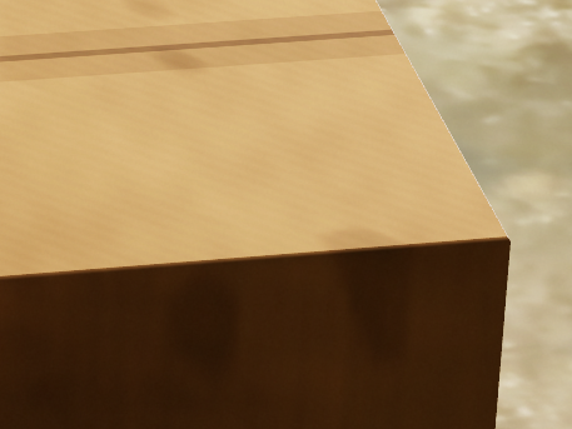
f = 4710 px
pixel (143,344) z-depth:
2.20 metres.
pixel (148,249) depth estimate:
2.19 metres.
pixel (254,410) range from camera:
2.23 metres.
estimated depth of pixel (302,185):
2.25 metres.
